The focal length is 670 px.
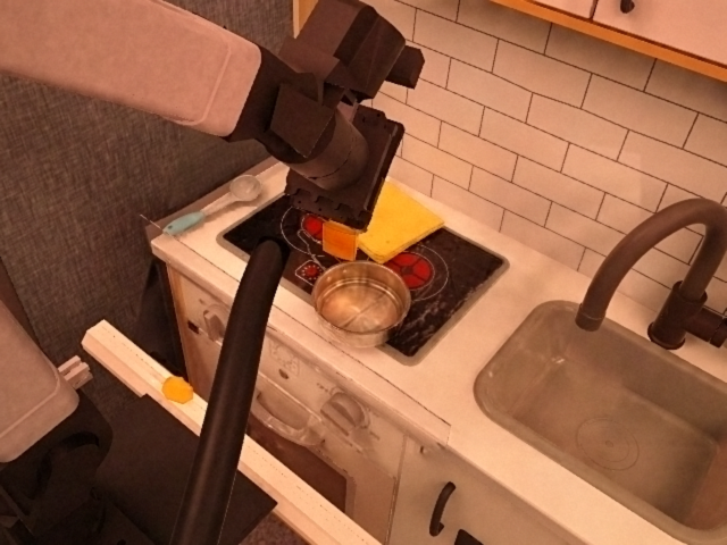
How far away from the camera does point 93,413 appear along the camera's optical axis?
421 mm

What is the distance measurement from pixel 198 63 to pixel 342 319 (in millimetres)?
364

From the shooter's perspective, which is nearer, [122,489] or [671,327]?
[122,489]

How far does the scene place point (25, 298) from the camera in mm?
755

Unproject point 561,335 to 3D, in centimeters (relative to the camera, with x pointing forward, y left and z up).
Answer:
(72.8, -21.4, -6.8)

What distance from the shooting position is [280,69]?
39.5 cm

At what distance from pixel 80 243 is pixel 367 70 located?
1.526 feet

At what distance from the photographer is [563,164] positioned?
68.9cm

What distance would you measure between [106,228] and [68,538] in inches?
16.44

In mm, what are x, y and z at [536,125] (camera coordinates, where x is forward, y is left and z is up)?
(685, -176, 149)

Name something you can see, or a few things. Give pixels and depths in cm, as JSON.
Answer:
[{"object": "spoon", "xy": [250, 186], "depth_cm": 82.2}, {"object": "tap spout", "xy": [680, 217], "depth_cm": 53.1}, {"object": "silver metal pot", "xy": [362, 298], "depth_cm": 69.7}, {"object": "oven knob", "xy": [350, 420], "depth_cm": 66.7}]

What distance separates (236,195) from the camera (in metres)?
0.807

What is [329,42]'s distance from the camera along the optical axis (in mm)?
450

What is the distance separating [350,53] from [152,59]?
6.43 inches

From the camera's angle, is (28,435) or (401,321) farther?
(401,321)

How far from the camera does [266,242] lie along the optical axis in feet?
0.727

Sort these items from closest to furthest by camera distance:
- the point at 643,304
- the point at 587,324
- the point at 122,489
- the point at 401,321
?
the point at 122,489
the point at 587,324
the point at 401,321
the point at 643,304

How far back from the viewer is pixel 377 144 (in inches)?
22.27
